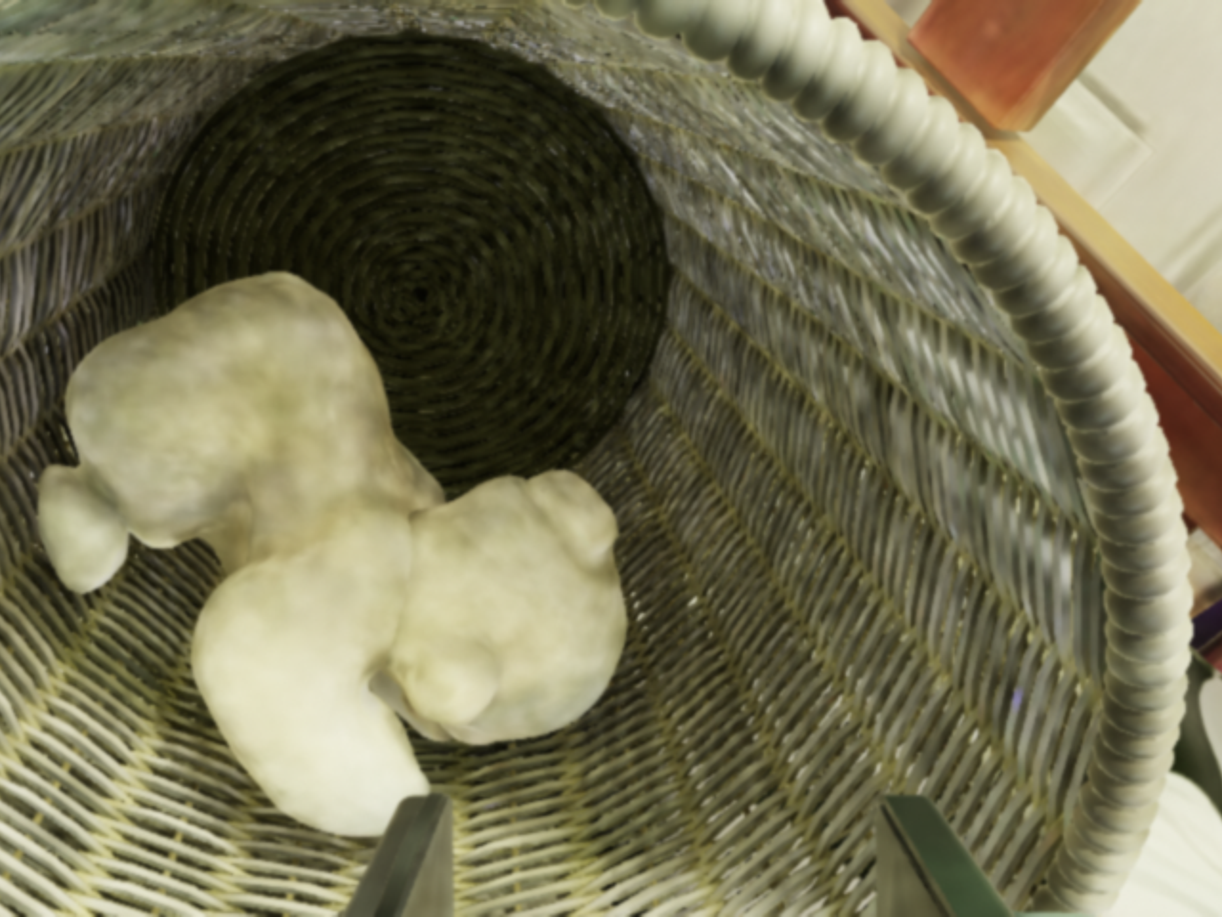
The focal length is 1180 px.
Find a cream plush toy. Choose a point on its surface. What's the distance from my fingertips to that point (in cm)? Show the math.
Where the fingertips would meet: at (665, 863), depth ≈ 14.7 cm
Cream plush toy: at (340, 516), depth ≈ 30.6 cm
Forward = object depth - fingertip depth = 30.6 - 14.7 = 15.9 cm
Right of the fingertips ≈ -7.8 cm
Down from the fingertips ≈ -3.6 cm
Straight-line distance = √(forward² + right² + down²) = √(15.9² + (-7.8)² + (-3.6)²) = 18.1 cm
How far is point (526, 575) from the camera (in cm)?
30.7
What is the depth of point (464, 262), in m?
0.42
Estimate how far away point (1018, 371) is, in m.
0.19
